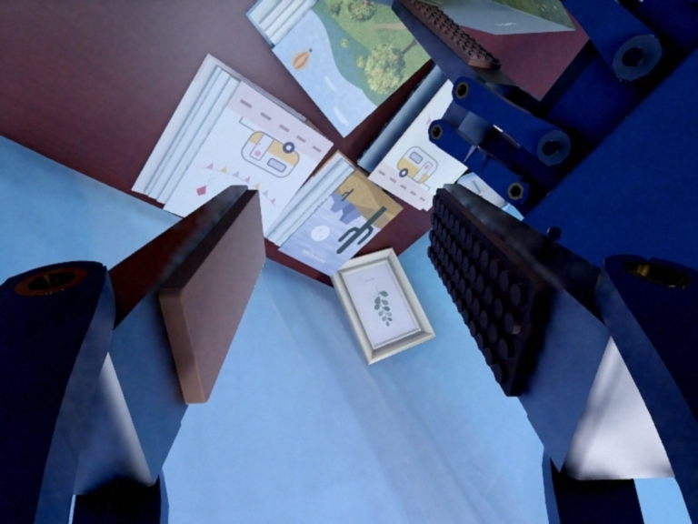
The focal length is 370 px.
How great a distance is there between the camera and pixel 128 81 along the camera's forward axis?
1.130 ft

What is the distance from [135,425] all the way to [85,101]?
40.7cm

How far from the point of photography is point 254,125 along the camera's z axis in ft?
1.321

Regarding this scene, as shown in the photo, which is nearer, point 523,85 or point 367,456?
point 367,456

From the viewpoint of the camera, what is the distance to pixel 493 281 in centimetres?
6.2

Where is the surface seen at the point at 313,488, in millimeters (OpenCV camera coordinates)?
(-33, 209, 339)

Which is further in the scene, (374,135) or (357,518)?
(374,135)

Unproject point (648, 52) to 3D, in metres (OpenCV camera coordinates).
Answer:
(0.075, -0.053, 0.093)

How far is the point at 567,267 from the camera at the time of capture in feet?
0.168

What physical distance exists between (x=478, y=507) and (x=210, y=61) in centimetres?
68.9

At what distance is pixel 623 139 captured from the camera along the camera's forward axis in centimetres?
9.8

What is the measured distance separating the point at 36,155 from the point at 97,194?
59mm

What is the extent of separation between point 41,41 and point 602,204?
0.408m

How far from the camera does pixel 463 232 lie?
0.073 m

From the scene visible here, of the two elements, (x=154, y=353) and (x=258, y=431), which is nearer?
(x=154, y=353)

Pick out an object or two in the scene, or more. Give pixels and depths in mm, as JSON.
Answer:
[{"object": "painted landscape photo album", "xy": [313, 218], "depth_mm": 562}, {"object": "white illustrated photo album", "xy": [207, 157], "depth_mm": 410}]

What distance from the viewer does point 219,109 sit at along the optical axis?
0.384 m

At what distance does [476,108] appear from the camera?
0.445 ft
